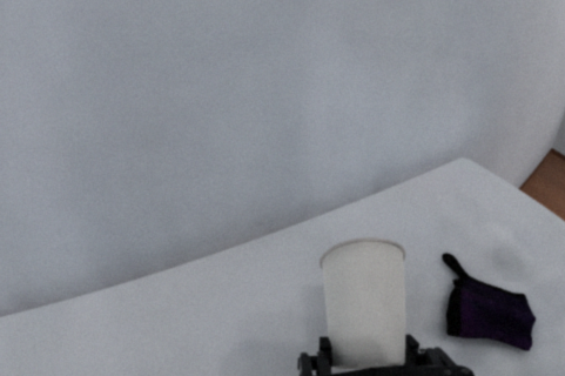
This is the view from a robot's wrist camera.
The point at (411,80) lies roughly 0.380 m from the fingertips.
Measured from the fingertips in the gripper frame, the point at (316,56) lies 0.031 m left, 0.276 m up and 0.071 m forward.
To be level with the point at (99,216), the gripper must still advance 0.044 m.
The end effector points straight at the point at (99,216) after shifting 0.264 m left and 0.092 m up.
